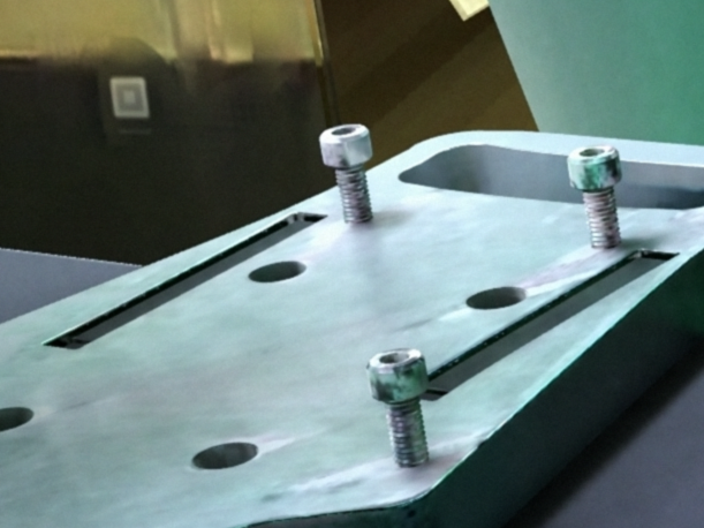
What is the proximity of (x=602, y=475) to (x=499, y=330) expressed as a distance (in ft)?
0.176

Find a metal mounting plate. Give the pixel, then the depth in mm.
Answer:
(196,374), 905 mm

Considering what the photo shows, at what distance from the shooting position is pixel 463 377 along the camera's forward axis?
0.879m

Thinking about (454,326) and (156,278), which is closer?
(454,326)

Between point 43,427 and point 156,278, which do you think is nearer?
point 43,427

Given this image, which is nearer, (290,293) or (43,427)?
(43,427)

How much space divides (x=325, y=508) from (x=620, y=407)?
10.7 centimetres

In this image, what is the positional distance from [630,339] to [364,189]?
0.118 meters

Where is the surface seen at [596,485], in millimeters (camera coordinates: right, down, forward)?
(55, 50, 857)

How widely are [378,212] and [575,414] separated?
141 millimetres

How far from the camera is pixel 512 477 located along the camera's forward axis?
0.847 metres

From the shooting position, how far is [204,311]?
3.107ft

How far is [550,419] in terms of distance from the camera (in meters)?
0.863

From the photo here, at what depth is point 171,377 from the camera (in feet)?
2.973

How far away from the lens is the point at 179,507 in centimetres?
82.8

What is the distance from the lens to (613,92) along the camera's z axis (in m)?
1.328

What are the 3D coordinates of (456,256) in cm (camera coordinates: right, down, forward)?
(2.6, -0.2, 95.5)

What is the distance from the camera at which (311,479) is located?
2.726 ft
